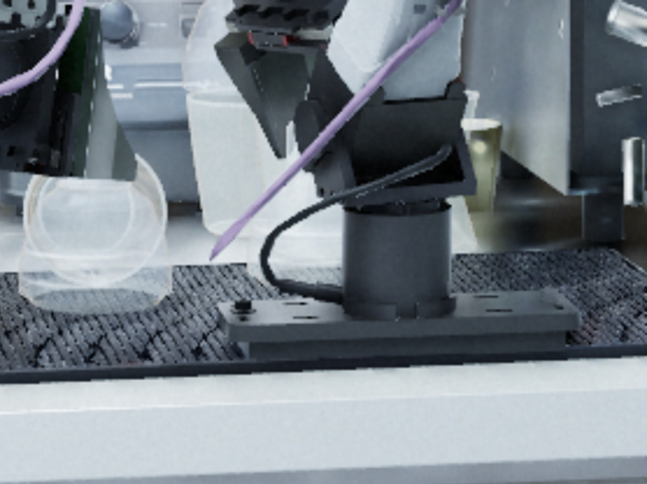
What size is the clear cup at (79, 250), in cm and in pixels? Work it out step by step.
Physical size: about 8.7 cm
Edges: (23, 250), (166, 250)
Size in the image = 166 - 23 = 143 px
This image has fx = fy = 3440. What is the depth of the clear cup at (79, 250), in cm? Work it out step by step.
Depth = focal length * physical size / size in the image = 3440 * 8.7 / 143 = 209.3 cm
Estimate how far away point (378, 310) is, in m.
1.93
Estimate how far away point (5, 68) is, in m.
1.98
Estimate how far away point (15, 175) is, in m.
2.43
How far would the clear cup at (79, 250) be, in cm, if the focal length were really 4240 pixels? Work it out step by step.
Depth = focal length * physical size / size in the image = 4240 * 8.7 / 143 = 258.0 cm
